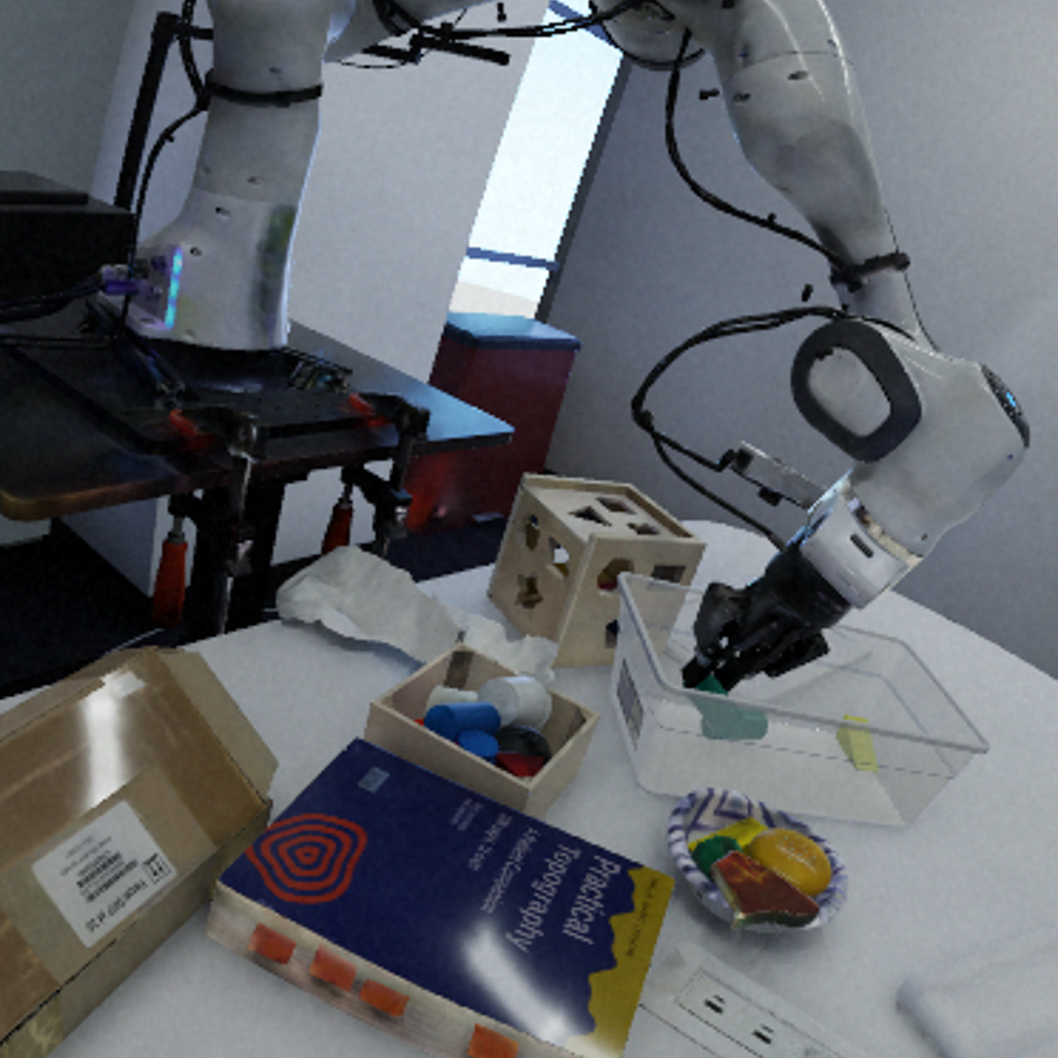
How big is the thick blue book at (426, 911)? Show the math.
Actual span ≈ 24.1 cm
Opposite edges: (257, 836), (636, 1004)
Span in the image = √((636 - 257)² + (1004 - 836)²) = 415 px
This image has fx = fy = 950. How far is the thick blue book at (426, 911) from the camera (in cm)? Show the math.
Distance from the camera = focal length · actual span / span in the image = 950 · 24.1 / 415 = 55.2 cm
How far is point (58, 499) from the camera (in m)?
0.583
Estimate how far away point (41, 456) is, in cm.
62.6
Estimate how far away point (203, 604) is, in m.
0.907
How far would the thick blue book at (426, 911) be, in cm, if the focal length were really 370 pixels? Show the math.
Distance from the camera = focal length · actual span / span in the image = 370 · 24.1 / 415 = 21.5 cm
